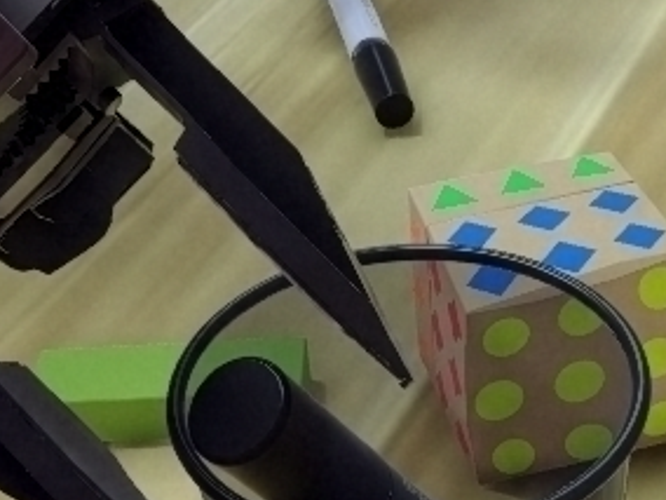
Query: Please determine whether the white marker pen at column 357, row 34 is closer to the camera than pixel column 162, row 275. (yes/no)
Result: no
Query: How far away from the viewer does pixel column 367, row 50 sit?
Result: roughly 0.581 meters
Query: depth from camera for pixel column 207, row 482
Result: roughly 0.287 meters
